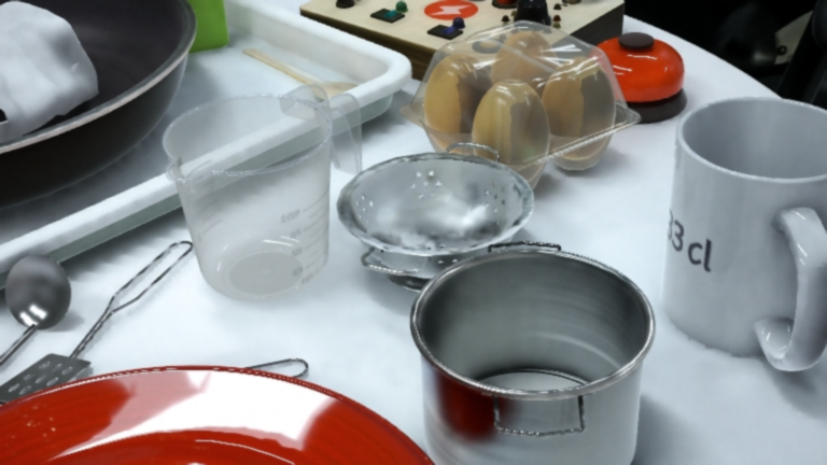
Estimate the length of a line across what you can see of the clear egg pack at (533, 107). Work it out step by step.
True span ≈ 11.5 cm
Opposite edges: (430, 60), (609, 142)
Span in pixels = √((609 − 430)² + (142 − 60)²) = 197 px
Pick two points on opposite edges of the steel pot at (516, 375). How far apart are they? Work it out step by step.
True span ≈ 8.6 cm
Opposite edges: (419, 353), (647, 353)
Span in pixels = 647 − 419 = 228 px
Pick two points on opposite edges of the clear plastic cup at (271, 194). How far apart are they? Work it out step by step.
True span ≈ 10.8 cm
Opposite edges: (255, 93), (288, 296)
Span in pixels = √((288 − 255)² + (296 − 93)²) = 206 px
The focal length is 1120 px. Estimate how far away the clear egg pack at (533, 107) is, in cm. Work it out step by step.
Distance = focal length × true span / span in pixels = 1120 × 11.5 / 197 = 65.4 cm
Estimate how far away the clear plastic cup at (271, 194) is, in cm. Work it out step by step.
Distance = focal length × true span / span in pixels = 1120 × 10.8 / 206 = 58.7 cm
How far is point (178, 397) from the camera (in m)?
0.48
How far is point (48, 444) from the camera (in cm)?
46.8
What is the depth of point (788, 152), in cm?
54.1
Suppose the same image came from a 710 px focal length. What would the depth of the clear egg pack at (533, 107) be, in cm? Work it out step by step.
Distance = focal length × true span / span in pixels = 710 × 11.5 / 197 = 41.4 cm
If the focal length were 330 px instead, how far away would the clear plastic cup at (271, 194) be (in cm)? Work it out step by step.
Distance = focal length × true span / span in pixels = 330 × 10.8 / 206 = 17.3 cm
